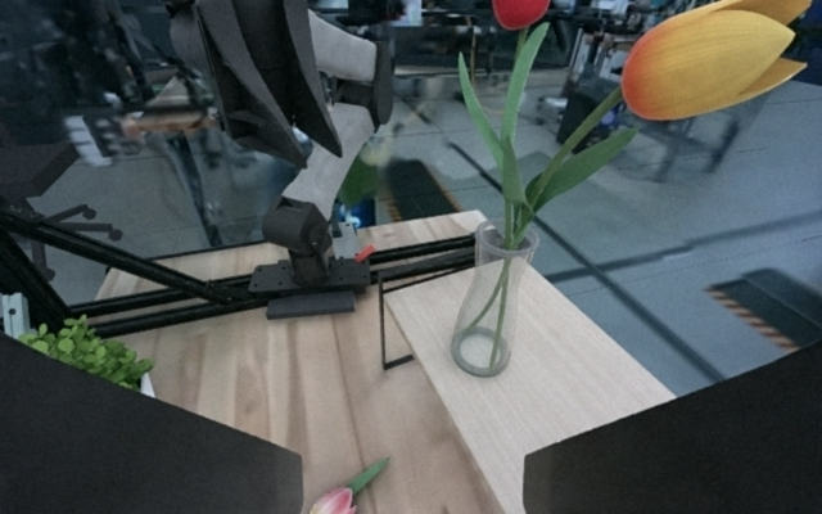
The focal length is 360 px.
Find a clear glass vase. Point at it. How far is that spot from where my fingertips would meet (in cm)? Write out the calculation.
Where the fingertips would meet: at (413, 476), depth ~ 7.7 cm
Clear glass vase: at (496, 294), depth ~ 27.9 cm
Forward = object depth - fingertip depth = 27.9 - 7.7 = 20.2 cm
Right of the fingertips ~ 6.7 cm
Down from the fingertips ~ -1.8 cm
Total distance = sqrt(forward**2 + right**2 + down**2) = sqrt(20.2**2 + 6.7**2 + (-1.8)**2) = 21.4 cm
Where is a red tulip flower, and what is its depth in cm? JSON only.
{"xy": [511, 13], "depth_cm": 22.7}
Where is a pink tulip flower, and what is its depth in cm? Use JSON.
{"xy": [324, 505], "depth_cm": 34.8}
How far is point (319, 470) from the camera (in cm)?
40.3
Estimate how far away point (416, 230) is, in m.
0.79
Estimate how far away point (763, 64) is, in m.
0.10
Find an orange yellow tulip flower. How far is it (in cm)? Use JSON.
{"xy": [716, 46], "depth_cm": 10.3}
